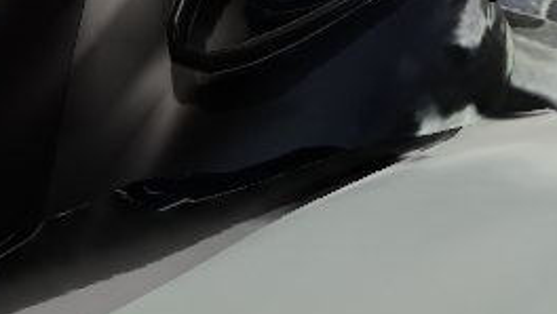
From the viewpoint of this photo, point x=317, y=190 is 11.5 cm away.
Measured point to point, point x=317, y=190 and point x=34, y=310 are 6.8 cm apart.
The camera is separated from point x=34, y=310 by 9.1 cm.
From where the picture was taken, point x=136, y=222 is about 10.8 cm away.
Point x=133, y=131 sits 9.5 cm from the camera.
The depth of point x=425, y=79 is 13.7 cm.
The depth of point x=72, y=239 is 10.4 cm.
